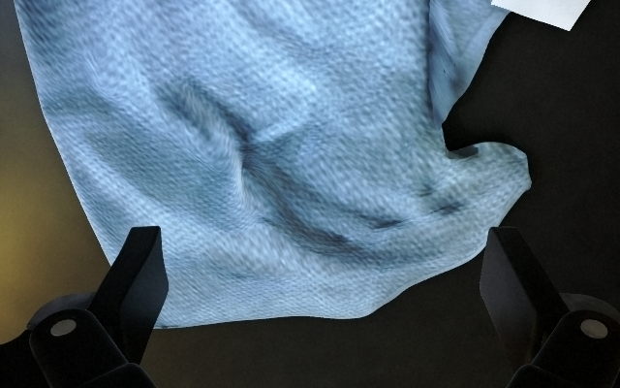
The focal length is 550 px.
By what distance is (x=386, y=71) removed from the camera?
0.276 m

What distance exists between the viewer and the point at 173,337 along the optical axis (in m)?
0.496

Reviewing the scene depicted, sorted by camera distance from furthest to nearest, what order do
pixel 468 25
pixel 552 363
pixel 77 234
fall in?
pixel 77 234 → pixel 468 25 → pixel 552 363

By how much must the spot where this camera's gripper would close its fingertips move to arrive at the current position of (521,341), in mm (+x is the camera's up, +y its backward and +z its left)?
(-21, 40, -43)

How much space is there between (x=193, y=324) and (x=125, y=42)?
0.265 meters

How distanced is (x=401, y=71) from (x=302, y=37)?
5.3 centimetres

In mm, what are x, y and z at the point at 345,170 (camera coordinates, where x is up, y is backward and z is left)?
(13, -301, -19)

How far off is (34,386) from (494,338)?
1.305ft

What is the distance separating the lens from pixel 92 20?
0.294 meters

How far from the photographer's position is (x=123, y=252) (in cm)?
13.2

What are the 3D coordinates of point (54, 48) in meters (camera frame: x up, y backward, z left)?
(0.081, -0.306, 0.143)

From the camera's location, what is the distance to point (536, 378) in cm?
8.6

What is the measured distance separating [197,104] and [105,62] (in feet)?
0.208

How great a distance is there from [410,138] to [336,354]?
25.1 centimetres

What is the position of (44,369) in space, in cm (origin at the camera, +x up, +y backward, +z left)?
(-3.0, -9.4, 4.6)

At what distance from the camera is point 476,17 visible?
26.2 centimetres

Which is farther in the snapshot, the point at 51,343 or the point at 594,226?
the point at 594,226

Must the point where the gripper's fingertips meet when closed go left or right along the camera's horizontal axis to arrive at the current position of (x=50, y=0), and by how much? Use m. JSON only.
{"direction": "left", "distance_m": 0.136}

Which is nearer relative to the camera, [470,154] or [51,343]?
[51,343]

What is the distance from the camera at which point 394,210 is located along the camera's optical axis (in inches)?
13.37

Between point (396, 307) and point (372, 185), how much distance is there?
14.9cm

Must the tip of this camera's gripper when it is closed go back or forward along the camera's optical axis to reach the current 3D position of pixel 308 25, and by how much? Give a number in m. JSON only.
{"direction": "forward", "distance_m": 0.114}

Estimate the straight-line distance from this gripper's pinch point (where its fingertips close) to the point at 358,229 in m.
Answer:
0.187

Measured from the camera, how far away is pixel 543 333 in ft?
0.367

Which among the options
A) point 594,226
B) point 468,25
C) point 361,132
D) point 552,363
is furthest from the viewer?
point 594,226

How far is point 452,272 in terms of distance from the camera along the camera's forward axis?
39.4 centimetres

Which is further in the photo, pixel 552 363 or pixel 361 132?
pixel 361 132
